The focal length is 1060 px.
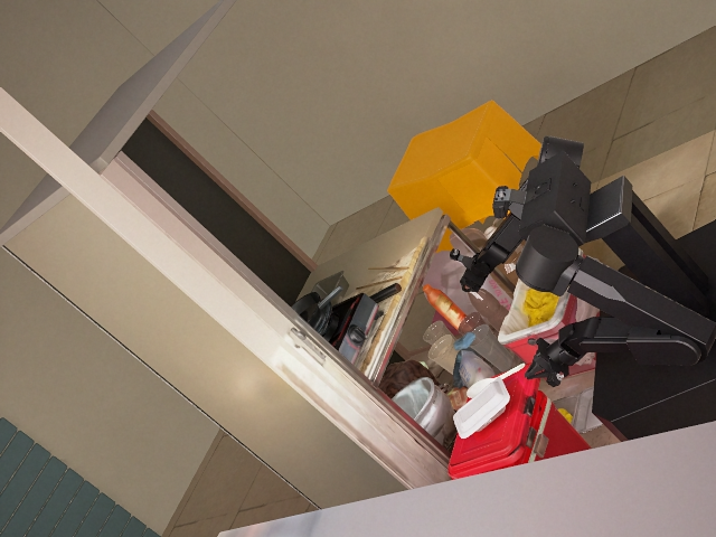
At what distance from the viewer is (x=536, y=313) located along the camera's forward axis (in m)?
3.37

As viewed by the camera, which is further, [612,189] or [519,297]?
[519,297]

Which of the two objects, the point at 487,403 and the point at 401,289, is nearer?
the point at 487,403

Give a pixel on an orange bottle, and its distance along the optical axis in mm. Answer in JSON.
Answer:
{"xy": [446, 310], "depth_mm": 3574}

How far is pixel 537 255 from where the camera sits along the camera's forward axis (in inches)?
94.59

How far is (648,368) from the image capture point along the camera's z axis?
265.1cm

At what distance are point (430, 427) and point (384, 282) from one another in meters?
0.47

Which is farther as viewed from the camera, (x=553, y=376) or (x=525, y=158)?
(x=525, y=158)

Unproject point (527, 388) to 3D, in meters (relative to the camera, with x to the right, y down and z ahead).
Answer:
(0.459, 0.326, 2.863)

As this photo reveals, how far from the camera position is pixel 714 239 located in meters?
2.83

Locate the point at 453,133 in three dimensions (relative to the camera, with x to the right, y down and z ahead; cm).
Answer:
(32.4, -45.6, 357.6)

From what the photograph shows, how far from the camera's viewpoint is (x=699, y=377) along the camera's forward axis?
2.49 meters

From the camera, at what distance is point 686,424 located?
256.2 centimetres

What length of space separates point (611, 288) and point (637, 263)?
23.0 centimetres

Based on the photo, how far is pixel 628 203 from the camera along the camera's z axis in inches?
100.03

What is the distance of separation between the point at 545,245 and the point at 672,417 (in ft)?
1.80

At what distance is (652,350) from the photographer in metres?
2.40

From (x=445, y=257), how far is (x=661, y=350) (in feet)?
4.55
